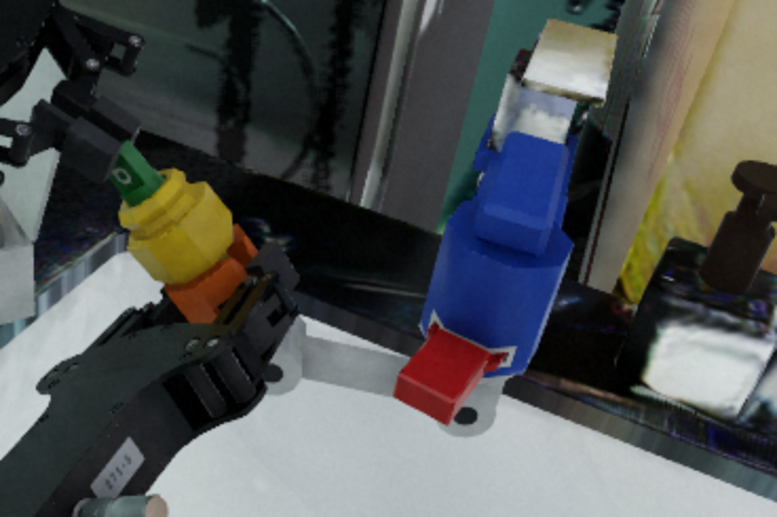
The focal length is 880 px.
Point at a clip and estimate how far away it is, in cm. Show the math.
Position in the image: (444, 357)
Endpoints: (416, 353), (472, 389)
Size in pixels = √((472 − 416)² + (389 − 353)²) = 67 px
Real size ≈ 2.3 cm
Depth = focal length × real size / size in pixels = 880 × 2.3 / 67 = 30.2 cm
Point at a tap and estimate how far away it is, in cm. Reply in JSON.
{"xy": [550, 98], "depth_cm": 45.9}
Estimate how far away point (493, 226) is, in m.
0.309
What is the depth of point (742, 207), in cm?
45.0
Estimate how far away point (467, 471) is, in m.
0.517
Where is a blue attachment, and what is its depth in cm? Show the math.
Position in the image: (488, 271)
Endpoints: (445, 228), (565, 268)
Size in pixels = √((565 − 445)² + (268 − 228)²) = 126 px
Real size ≈ 4.4 cm
Depth = focal length × real size / size in pixels = 880 × 4.4 / 126 = 30.7 cm
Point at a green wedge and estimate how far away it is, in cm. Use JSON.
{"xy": [138, 178], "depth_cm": 32.0}
